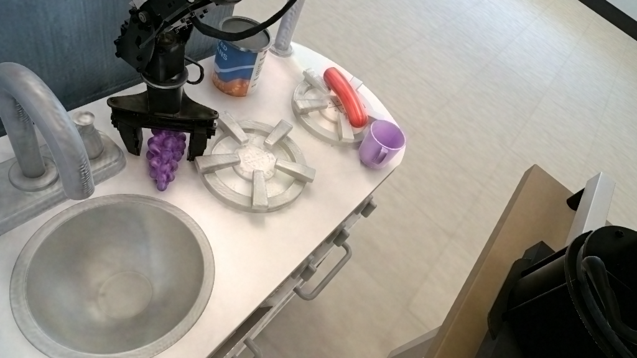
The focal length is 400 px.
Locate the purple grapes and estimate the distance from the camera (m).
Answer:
(167, 151), 0.407 m

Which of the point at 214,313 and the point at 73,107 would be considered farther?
the point at 73,107

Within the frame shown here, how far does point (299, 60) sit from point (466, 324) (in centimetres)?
45.5

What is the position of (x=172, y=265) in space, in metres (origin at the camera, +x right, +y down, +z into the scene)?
(-0.154, 0.091, 0.418)

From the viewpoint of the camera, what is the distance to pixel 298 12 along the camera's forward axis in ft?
1.869

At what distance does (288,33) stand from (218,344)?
1.442 feet

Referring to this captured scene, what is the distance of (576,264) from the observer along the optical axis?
0.236 m

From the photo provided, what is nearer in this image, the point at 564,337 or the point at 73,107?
the point at 564,337

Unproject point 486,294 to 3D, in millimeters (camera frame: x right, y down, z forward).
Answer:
(151, 104, 358)

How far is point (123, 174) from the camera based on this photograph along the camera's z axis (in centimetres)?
41.2

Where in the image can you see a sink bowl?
(117,297)

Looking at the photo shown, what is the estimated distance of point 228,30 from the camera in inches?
19.30

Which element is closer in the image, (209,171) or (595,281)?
(595,281)

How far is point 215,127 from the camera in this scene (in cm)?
41.4

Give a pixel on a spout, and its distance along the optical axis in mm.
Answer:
[37, 99], 244 mm

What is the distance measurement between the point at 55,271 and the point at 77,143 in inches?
6.81

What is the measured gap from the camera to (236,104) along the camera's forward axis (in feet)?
1.723

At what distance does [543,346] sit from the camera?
0.243 metres

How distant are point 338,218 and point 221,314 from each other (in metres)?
0.176

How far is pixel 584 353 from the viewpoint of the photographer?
22.2cm
